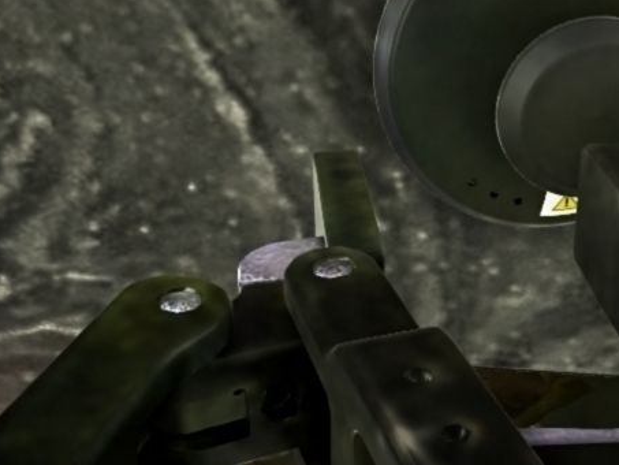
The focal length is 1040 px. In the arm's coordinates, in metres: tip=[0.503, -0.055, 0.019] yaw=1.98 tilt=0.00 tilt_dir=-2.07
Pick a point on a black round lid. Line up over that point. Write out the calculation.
Black round lid: at (524, 40)
Spot straight below the gripper: (418, 84)
Offset right in the image ~ 0.022 m
Offset up in the image ~ 0.010 m
Image right, in the arm's axes = (cos(yaw), sin(yaw)) = (cos(1.98), sin(1.98)) = (-0.398, 0.917)
Image up, in the arm's axes = (-sin(yaw), cos(yaw)) = (-0.917, -0.398)
Move = offset right * image right + offset up * image up = 0.022 * (-0.398, 0.917) + 0.010 * (-0.917, -0.398) = (-0.018, 0.016) m
New position = tip + move = (0.503, -0.055) + (-0.018, 0.016) = (0.485, -0.039) m
Length of the move = sqrt((-0.018)**2 + 0.016**2) = 0.024 m
Lined up before moving (within 0.02 m)? 0.024 >= 0.02, so no
